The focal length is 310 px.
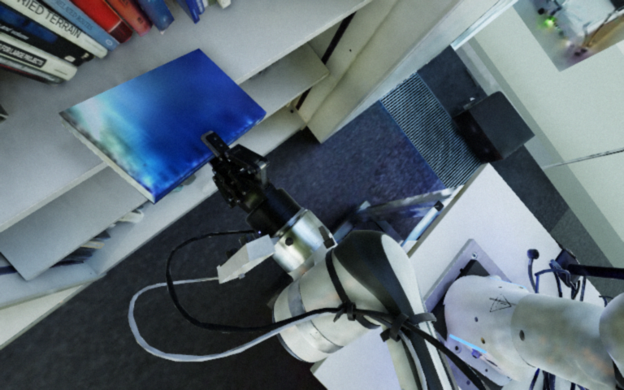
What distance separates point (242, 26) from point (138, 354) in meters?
1.16

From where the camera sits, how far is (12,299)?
0.62 metres

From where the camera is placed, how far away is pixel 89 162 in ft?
1.50

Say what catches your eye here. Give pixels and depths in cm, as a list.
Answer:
- blue book (123, 124): 39.6 cm
- black box (483, 123): 157.0 cm
- red book (107, 13): 42.8 cm

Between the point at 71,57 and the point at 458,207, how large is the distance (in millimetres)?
746

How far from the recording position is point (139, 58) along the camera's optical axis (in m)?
0.50

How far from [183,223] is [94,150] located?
890mm

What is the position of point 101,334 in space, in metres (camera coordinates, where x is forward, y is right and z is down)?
(1.095, -0.749, 0.495)

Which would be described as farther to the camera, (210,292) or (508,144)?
(508,144)

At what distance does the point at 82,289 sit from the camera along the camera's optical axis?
1087 mm

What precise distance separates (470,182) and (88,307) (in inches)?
51.02

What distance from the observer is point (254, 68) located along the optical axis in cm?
55.1

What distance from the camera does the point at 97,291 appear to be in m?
1.11

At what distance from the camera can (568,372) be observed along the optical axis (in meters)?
0.41

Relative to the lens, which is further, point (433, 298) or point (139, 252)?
point (139, 252)

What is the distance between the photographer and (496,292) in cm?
54.3

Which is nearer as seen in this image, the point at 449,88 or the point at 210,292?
the point at 210,292

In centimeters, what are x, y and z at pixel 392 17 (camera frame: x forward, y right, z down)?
(73.1, 19.2, -42.1)
